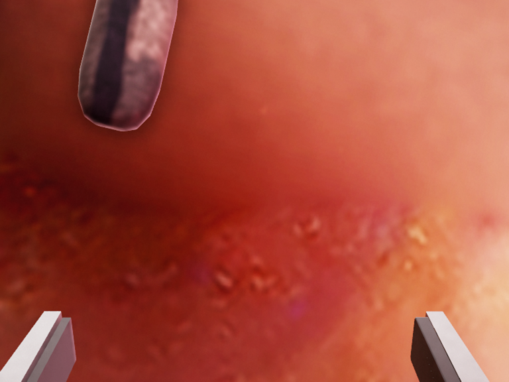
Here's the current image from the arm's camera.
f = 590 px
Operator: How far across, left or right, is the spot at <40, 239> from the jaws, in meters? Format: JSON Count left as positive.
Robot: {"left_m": 0.079}
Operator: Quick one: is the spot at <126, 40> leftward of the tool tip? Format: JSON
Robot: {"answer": true}
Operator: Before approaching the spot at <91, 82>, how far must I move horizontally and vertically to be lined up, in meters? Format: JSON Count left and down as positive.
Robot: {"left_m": 0.056, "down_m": -0.046}
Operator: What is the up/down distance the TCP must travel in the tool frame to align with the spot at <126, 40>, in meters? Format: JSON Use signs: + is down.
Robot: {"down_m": -0.060}
